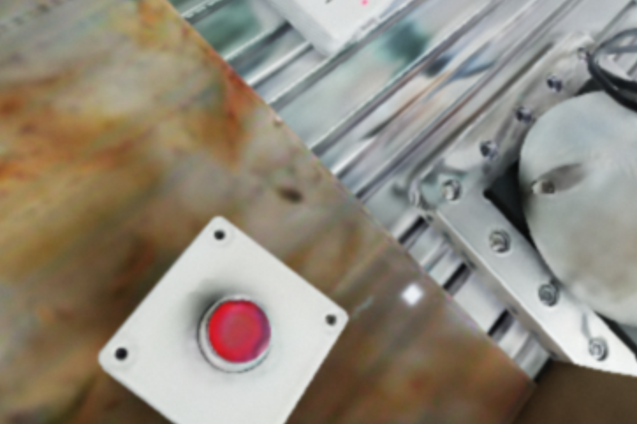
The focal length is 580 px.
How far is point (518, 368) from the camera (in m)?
0.356
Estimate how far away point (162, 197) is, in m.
0.328
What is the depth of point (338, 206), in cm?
35.9
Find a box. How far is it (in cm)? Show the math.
Location: (217, 347)
Edge pixels: (169, 420), (286, 267)
Apparent size = √((286 - 169)² + (420 - 267)²) = 193 px
Actual size ≈ 7.3 cm
Distance = focal length · actual size / apparent size = 580 · 7.3 / 193 = 21.9 cm
